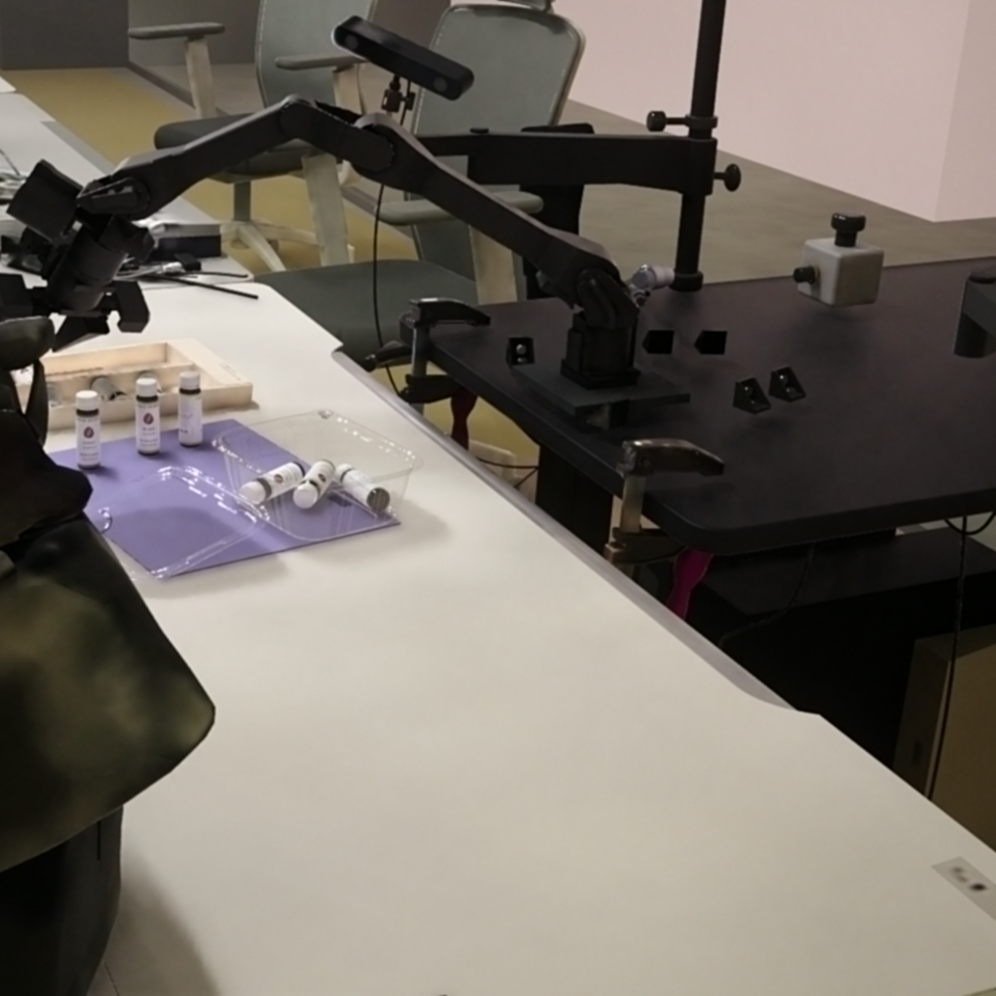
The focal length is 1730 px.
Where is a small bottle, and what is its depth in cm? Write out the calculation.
Position in the image: (150, 430)
Endpoints: (147, 396), (147, 456)
Size in pixels = 456 - 396 = 60 px
Physical size: about 6.4 cm
Depth = focal length * physical size / size in pixels = 1730 * 6.4 / 60 = 184.5 cm
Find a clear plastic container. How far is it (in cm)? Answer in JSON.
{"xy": [157, 538], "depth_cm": 155.5}
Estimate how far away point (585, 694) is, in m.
1.349
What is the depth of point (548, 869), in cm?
112.9
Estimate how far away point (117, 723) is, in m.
0.841
